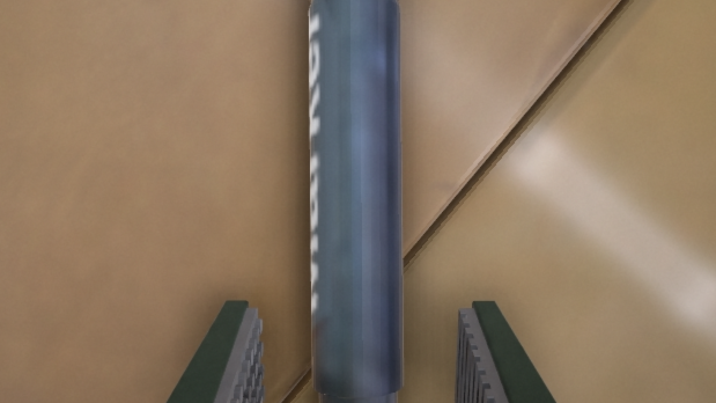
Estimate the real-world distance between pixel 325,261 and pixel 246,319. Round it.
2 centimeters
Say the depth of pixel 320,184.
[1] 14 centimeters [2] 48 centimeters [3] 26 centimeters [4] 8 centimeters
1
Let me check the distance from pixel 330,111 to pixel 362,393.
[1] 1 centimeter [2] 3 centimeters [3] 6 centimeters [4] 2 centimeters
3
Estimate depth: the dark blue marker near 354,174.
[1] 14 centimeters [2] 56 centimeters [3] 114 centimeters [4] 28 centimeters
1
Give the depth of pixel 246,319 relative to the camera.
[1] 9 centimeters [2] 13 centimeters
2
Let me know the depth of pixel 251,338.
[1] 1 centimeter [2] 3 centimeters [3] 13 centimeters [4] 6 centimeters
3
